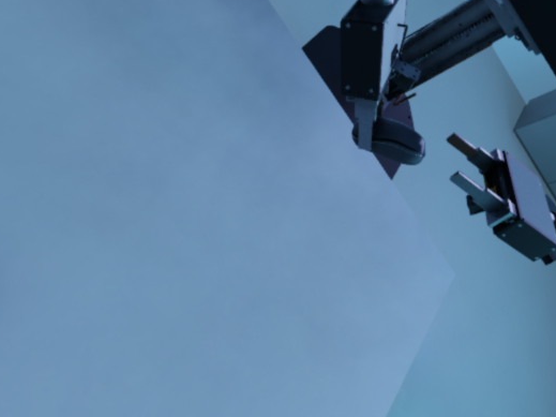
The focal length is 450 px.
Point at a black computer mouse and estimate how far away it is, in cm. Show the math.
Location: (393, 133)
Edge pixels: (391, 159), (404, 124)
Size in pixels = sqrt((404 - 391)^2 + (159 - 124)^2) = 37 px
True size ≈ 5.1 cm
Distance = focal length * true size / size in pixels = 450 * 5.1 / 37 = 62.0 cm
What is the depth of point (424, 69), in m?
1.478
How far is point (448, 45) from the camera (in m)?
1.390
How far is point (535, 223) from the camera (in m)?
0.594
